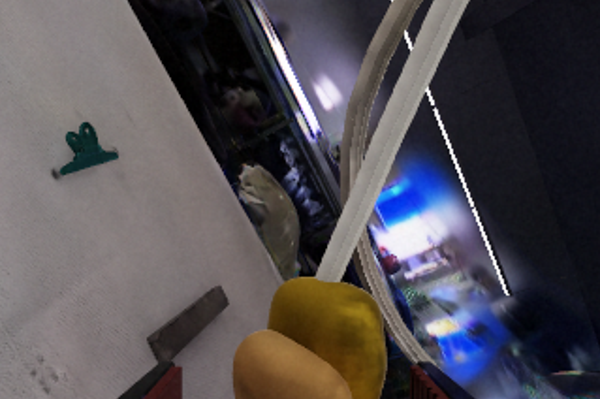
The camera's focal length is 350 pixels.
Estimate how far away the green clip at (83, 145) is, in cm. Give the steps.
Actual size ≈ 5.9 cm
Edges: (79, 130), (90, 167)
Size in the image = √((90 − 79)² + (167 − 130)²) = 39 px
Distance from the camera = focal length × actual size ÷ size in the image = 350 × 5.9 ÷ 39 = 52.9 cm
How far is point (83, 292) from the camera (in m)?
0.468
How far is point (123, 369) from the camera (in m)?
0.475
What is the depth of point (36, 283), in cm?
41.6
